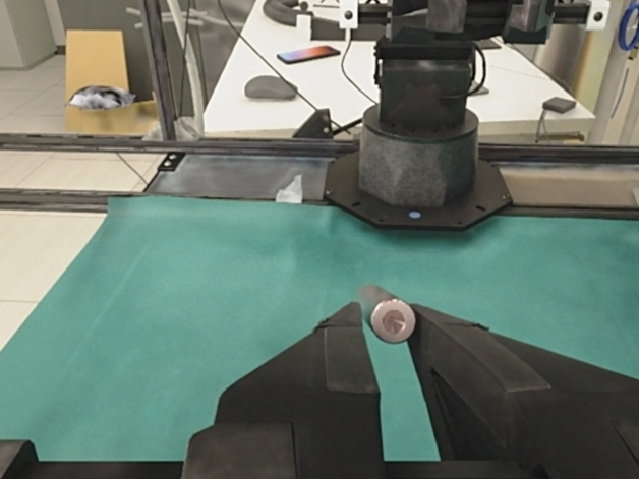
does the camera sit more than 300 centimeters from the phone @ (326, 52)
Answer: No.
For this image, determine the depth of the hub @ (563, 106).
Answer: The depth is 93.2 centimeters.
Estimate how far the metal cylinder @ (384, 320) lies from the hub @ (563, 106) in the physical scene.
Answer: Straight line: 91.1 centimeters.
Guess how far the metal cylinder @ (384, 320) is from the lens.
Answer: I'd say 14.5 centimeters.
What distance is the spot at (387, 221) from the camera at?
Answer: The depth is 56.1 centimeters.
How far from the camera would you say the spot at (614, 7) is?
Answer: It's 160.9 centimeters away.
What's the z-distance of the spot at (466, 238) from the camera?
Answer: Somewhere near 58.8 centimeters.
